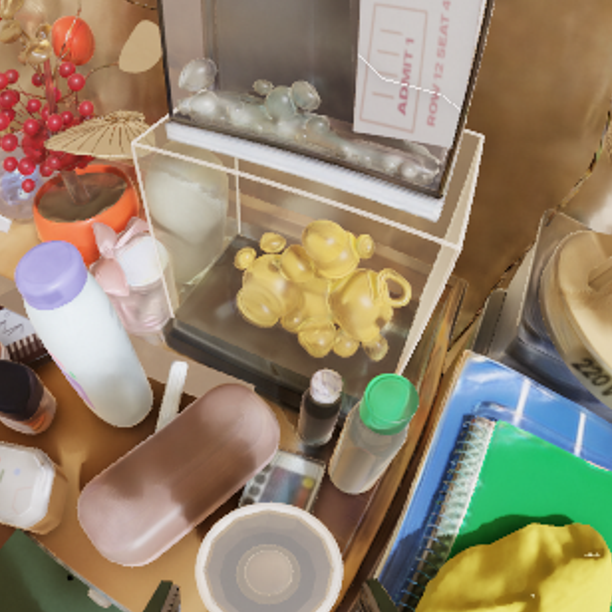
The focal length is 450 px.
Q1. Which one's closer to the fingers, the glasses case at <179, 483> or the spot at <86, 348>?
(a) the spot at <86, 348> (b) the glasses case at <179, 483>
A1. (b) the glasses case at <179, 483>

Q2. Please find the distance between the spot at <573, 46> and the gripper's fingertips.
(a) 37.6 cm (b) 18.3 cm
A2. (a) 37.6 cm

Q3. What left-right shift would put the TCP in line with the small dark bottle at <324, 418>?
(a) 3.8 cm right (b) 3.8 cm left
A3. (a) 3.8 cm right

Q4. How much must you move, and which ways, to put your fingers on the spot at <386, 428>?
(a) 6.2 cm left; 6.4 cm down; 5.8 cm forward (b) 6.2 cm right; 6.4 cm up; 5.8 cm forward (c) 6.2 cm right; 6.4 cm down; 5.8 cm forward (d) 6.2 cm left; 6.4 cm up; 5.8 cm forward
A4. (b) 6.2 cm right; 6.4 cm up; 5.8 cm forward

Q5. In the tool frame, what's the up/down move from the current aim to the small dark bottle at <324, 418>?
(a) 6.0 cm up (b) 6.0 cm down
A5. (a) 6.0 cm up

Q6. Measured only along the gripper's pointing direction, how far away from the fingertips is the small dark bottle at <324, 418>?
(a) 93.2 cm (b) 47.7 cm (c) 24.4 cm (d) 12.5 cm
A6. (d) 12.5 cm

